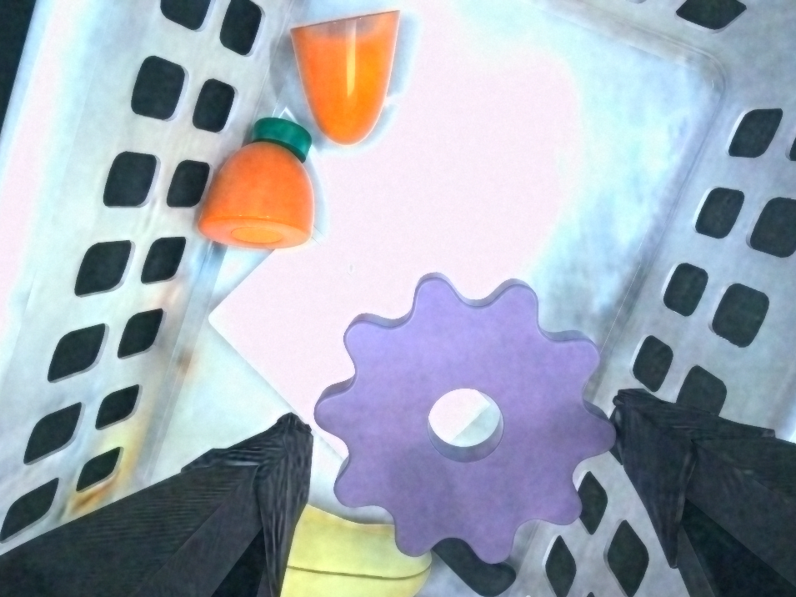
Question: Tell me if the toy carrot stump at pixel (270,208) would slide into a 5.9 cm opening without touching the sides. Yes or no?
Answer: Yes.

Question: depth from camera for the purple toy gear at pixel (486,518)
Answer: 15.0 cm.

